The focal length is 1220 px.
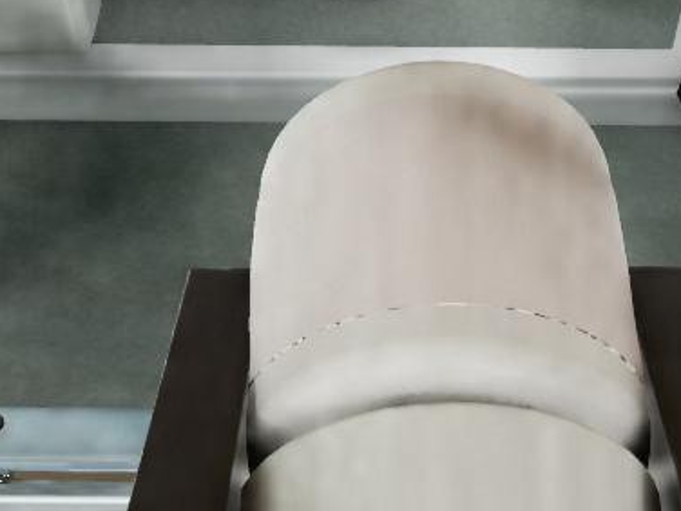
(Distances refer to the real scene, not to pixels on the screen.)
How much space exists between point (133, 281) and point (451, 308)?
0.21 meters

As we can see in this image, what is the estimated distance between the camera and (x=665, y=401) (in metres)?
0.09

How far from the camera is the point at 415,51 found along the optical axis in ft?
1.06

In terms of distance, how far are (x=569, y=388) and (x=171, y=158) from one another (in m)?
0.24

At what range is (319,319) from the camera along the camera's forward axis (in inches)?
3.53

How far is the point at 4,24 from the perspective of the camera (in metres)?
0.30

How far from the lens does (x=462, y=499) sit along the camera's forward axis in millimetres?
76

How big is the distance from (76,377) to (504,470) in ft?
0.68

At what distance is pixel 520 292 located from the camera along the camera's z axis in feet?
0.29

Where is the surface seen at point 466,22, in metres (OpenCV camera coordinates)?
(0.033, -0.060, 0.317)

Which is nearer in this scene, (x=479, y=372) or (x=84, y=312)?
(x=479, y=372)

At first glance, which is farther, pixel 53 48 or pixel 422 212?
pixel 53 48

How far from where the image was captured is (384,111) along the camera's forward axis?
0.10 metres

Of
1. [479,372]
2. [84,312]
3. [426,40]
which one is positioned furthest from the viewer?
[426,40]

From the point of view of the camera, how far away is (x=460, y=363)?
0.08 meters

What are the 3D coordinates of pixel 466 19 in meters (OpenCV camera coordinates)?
(0.033, -0.061, 0.316)

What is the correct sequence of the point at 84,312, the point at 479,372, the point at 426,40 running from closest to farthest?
the point at 479,372, the point at 84,312, the point at 426,40

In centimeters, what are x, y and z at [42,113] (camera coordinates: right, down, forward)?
(-7.9, -3.8, 33.1)

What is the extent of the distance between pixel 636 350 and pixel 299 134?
35 millimetres

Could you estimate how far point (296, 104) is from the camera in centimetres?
33.1

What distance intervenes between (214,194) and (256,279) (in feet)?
0.69
